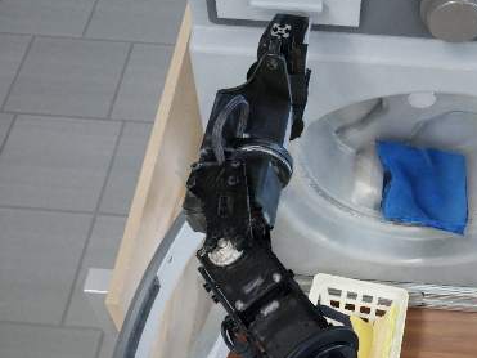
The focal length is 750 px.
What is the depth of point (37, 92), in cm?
214.7
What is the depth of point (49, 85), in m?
2.16
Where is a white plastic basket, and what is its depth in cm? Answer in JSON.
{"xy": [372, 289], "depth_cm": 78.0}
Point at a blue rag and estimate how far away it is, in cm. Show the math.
Position in the image: (432, 193)
Opposite edges: (414, 224), (426, 148)
Apparent span = √((426 - 414)² + (224 - 148)²) = 77 px
True span ≈ 8.4 cm
Distance from the camera = focal length × true span / apparent span = 750 × 8.4 / 77 = 81.8 cm
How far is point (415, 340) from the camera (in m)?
0.81
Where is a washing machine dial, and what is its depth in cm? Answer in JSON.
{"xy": [466, 4], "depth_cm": 48.6}
